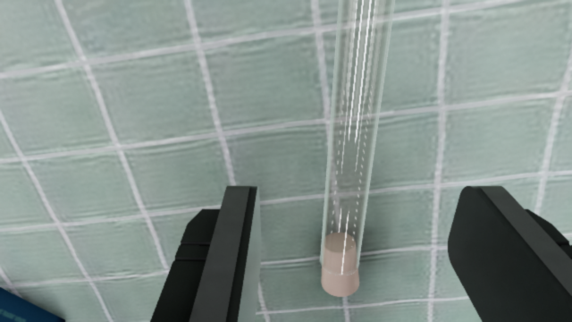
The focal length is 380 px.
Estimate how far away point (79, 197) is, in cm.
18.5
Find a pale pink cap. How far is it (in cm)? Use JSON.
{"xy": [334, 285], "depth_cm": 18.4}
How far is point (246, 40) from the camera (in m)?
0.149
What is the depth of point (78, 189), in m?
0.183
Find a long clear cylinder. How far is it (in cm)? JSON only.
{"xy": [363, 73], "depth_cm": 13.3}
